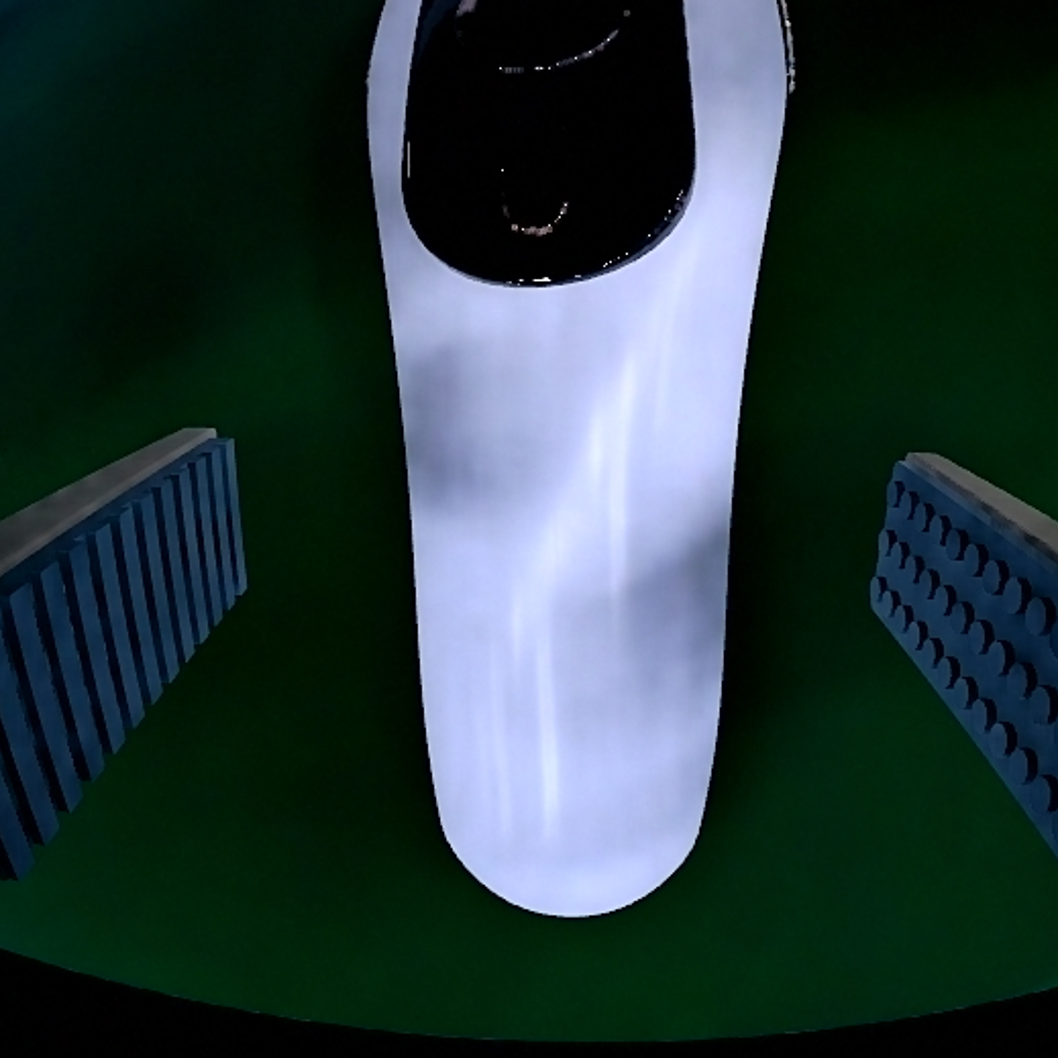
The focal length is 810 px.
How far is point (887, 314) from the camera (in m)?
0.140
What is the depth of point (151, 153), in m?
0.188
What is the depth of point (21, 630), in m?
0.048
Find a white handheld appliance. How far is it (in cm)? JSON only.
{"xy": [510, 245], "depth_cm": 9.5}
